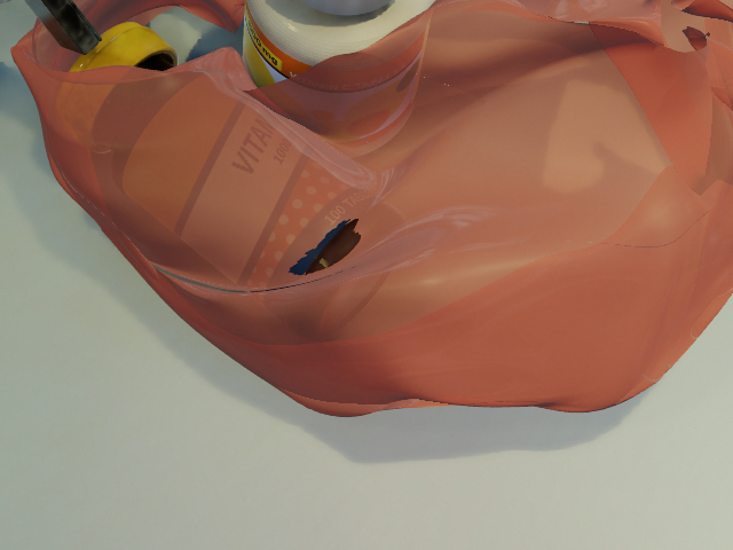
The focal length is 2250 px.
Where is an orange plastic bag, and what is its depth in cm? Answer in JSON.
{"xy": [348, 340], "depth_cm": 62.8}
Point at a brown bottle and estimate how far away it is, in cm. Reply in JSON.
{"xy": [331, 250], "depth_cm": 64.3}
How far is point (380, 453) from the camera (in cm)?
67.7
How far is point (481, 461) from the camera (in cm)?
67.5
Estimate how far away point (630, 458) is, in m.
0.674
